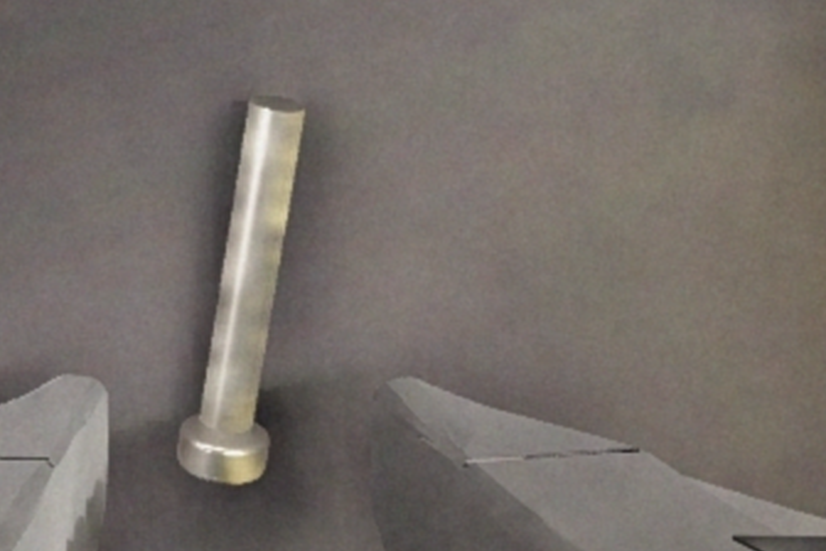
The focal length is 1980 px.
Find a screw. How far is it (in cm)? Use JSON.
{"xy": [239, 441], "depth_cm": 14.7}
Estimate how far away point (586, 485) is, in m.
0.11
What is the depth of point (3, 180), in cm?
14.6
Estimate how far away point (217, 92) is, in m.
0.14
